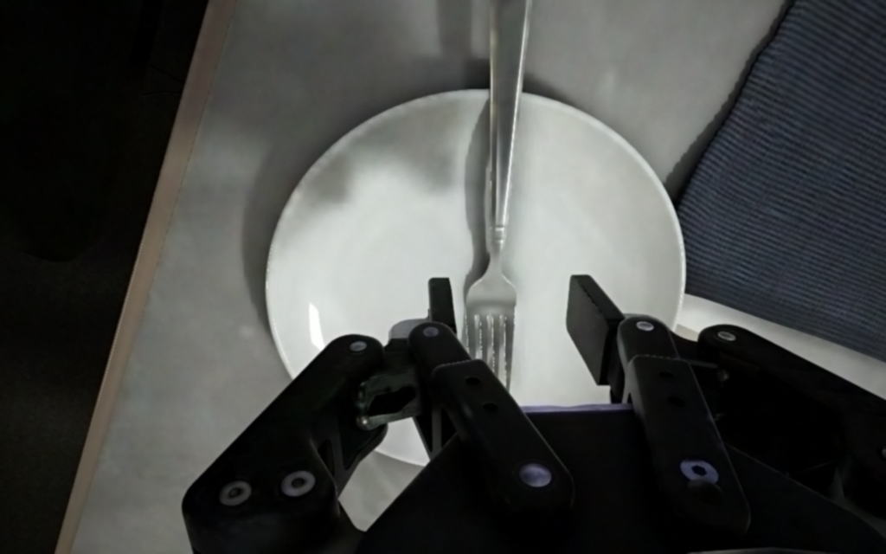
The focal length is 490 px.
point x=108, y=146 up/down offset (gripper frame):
4.1 centimeters up.
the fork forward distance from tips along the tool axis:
4.3 centimeters.
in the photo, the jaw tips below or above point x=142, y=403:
Above.
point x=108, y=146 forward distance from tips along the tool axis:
10.2 centimeters.
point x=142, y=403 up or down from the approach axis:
Down.
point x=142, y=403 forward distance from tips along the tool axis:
7.8 centimeters.
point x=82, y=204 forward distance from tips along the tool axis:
10.2 centimeters.
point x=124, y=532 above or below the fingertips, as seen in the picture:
Below.
